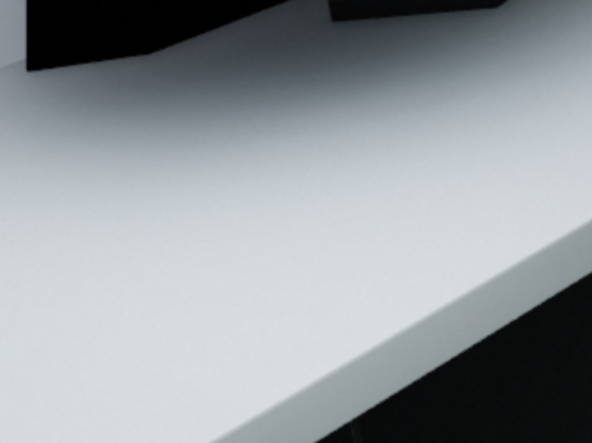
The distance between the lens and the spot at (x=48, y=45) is 962 mm.
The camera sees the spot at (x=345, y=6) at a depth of 925 mm.
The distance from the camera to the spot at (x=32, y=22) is 957 mm.
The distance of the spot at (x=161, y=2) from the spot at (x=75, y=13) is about 74 mm.
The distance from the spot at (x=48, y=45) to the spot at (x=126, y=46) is 67 mm.
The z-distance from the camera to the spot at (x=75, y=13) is 949 mm.
